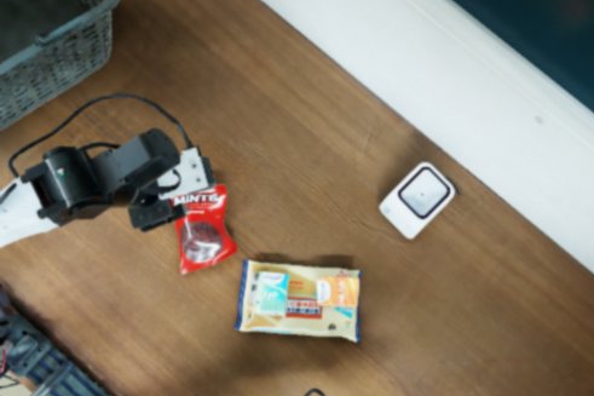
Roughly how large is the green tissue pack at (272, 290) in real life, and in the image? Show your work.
Actual span ≈ 7.3 cm
Edges: (270, 314), (274, 272)
Span in pixels = sqrt((274 - 270)^2 + (314 - 272)^2) = 42 px
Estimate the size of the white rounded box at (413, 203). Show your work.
Actual span ≈ 13.2 cm
Edges: (393, 224), (441, 175)
Span in pixels = sqrt((441 - 393)^2 + (224 - 175)^2) = 69 px
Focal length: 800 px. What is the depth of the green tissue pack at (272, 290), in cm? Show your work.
Depth = focal length * actual span / span in pixels = 800 * 7.3 / 42 = 139.0 cm
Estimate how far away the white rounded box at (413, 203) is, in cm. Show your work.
Depth = focal length * actual span / span in pixels = 800 * 13.2 / 69 = 153.0 cm
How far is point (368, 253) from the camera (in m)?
1.50
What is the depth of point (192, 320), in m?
1.40
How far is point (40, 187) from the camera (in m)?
0.97
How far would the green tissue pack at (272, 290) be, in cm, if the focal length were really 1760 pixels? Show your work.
Depth = focal length * actual span / span in pixels = 1760 * 7.3 / 42 = 305.9 cm
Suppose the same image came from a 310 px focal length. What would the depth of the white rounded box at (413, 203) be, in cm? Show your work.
Depth = focal length * actual span / span in pixels = 310 * 13.2 / 69 = 59.3 cm
